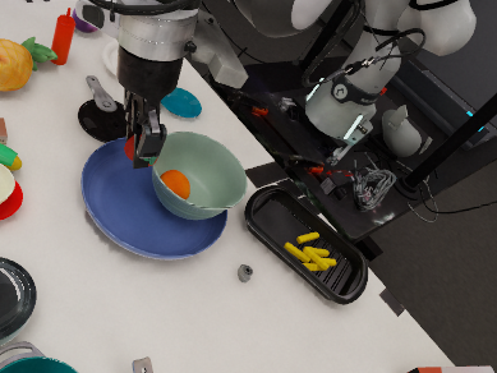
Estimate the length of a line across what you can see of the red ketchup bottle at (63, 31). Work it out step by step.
True size ~ 11.6 cm
Edge pixels: (56, 65), (69, 7)
Size in pixels = sqrt((69 - 56)**2 + (65 - 7)**2) = 59 px
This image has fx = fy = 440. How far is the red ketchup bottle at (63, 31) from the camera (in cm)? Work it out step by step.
Distance from the camera = focal length * true size / size in pixels = 440 * 11.6 / 59 = 86.5 cm
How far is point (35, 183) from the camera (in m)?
0.682
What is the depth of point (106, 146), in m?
0.746
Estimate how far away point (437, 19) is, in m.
0.861
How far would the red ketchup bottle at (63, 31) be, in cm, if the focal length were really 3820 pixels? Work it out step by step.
Distance from the camera = focal length * true size / size in pixels = 3820 * 11.6 / 59 = 751.1 cm
